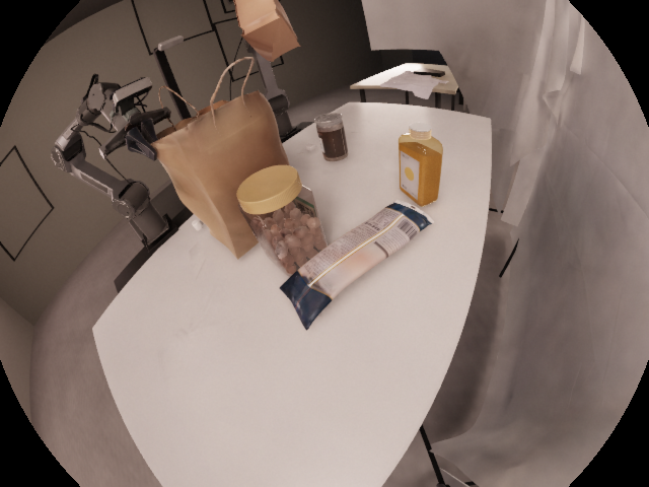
At what distance from the camera does the clear jar at pixel [279, 232] appear? I need it in centimetres. Use a full sentence.
Answer: In this image, the depth of the clear jar at pixel [279, 232] is roughly 32.1 cm.
How much more depth does the point at [493, 50] have than the bottle cap at pixel [420, 130]? I need it in centimetres. Use a full sentence.
Answer: The range offset of the point at [493, 50] beyond the bottle cap at pixel [420, 130] is 23.5 cm.
is the paper shopping bag at pixel [202, 176] behind the point at [527, 130] depth-wise
(Y/N)
Answer: N
In this picture, how far from the camera is the food packet at pixel [368, 241]? I need it in centimetres. Use a full sentence.
Answer: The range from the camera to the food packet at pixel [368, 241] is 37.9 cm.
